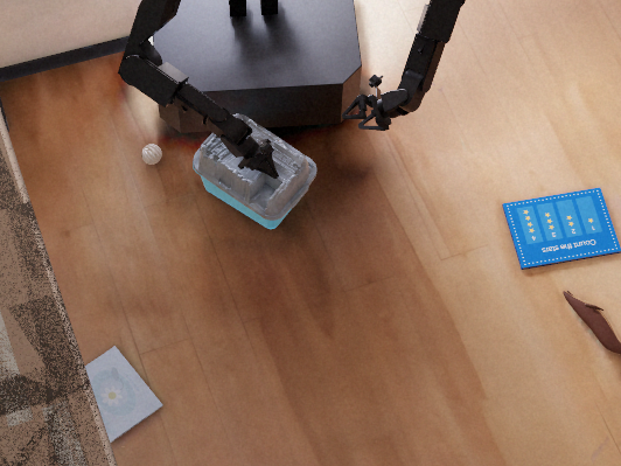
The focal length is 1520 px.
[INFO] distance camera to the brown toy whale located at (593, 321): 4.31 m
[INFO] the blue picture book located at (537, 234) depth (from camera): 4.46 m
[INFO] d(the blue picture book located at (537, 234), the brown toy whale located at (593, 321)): 0.32 m
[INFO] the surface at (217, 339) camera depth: 4.29 m
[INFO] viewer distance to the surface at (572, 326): 4.33 m
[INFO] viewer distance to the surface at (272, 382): 4.23 m
